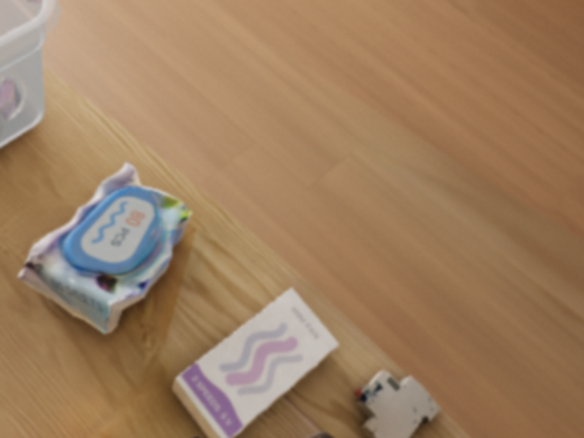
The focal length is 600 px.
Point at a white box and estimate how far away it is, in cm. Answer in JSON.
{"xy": [282, 327], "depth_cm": 60.9}
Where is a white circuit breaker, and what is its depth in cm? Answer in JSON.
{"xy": [387, 402], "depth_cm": 61.1}
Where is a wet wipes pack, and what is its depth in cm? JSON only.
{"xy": [133, 241], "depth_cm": 61.7}
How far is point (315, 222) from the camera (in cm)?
123.7
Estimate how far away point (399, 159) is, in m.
1.35
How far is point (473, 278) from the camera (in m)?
1.22
